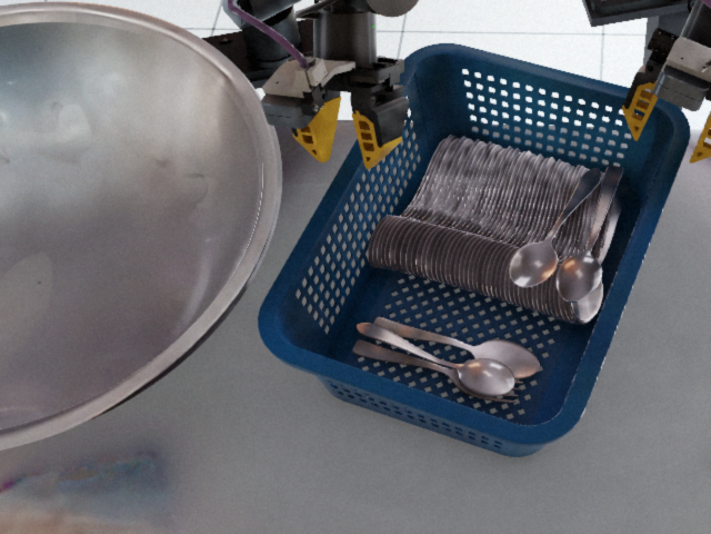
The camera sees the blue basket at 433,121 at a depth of 1.29 meters.
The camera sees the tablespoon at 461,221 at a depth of 1.23 meters.
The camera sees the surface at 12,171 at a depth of 1.36 meters.
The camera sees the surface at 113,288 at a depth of 1.25 meters.
